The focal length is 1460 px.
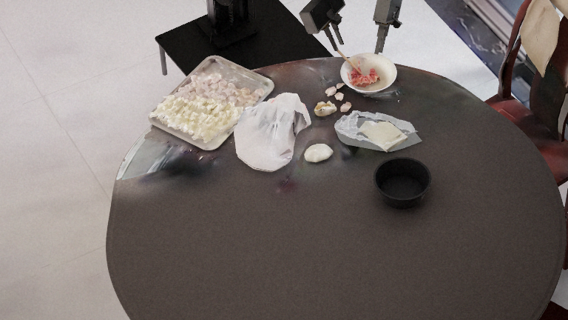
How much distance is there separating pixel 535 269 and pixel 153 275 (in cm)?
108.4

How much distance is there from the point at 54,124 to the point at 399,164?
1770 millimetres

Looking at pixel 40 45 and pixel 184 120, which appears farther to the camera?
pixel 40 45

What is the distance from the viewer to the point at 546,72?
15.878 feet

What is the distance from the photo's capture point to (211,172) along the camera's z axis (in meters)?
4.421

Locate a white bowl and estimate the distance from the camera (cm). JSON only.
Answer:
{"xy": [376, 62], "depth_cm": 467.4}

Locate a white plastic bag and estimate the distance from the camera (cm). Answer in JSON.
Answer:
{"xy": [268, 144], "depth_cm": 440.0}

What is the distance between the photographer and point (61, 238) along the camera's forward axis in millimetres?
5235

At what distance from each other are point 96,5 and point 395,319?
2.573 meters

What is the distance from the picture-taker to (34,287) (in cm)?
508.8

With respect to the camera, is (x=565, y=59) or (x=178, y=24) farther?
(x=178, y=24)

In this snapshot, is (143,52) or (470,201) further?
(143,52)

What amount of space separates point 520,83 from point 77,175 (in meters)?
1.751

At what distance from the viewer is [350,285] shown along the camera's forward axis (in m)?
4.114

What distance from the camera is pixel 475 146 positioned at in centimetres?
446.3

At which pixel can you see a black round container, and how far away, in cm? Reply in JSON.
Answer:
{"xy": [398, 187], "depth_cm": 435.5}

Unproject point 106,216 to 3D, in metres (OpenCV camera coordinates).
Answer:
(-0.646, 0.206, 5.301)

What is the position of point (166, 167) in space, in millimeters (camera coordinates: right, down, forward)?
(-357, 24, 4441)

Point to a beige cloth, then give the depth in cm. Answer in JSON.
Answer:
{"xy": [541, 28], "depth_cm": 473.0}

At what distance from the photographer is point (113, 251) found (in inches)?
166.31

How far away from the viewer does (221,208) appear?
4.323 meters
